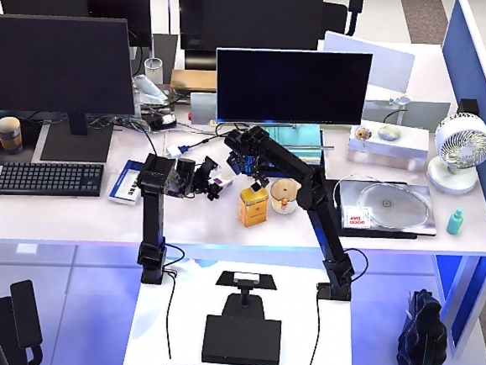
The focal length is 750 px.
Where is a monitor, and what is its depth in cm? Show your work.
Pixel: (326, 80)
Opposite edges: (216, 88), (366, 92)
Apparent span = √((366 − 216)² + (92 − 88)²) = 150 px
Actual span ≈ 52.9 cm
Depth = focal length × actual span / apparent span = 750 × 52.9 / 150 = 264.5 cm
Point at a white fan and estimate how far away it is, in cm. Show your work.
Pixel: (472, 136)
Opposite edges: (451, 194), (470, 114)
Apparent span = √((470 − 451)² + (194 − 114)²) = 82 px
Actual span ≈ 30.0 cm
Depth = focal length × actual span / apparent span = 750 × 30.0 / 82 = 274.4 cm
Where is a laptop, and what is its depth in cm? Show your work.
Pixel: (396, 200)
Opposite edges: (340, 205), (432, 211)
Apparent span = √((432 − 340)² + (211 − 205)²) = 92 px
Actual span ≈ 33.1 cm
Depth = focal length × actual span / apparent span = 750 × 33.1 / 92 = 269.8 cm
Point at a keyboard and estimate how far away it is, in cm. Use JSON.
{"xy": [45, 173], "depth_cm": 267.9}
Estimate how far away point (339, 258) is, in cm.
231.9
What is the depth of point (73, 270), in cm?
333.5
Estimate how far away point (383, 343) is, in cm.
315.4
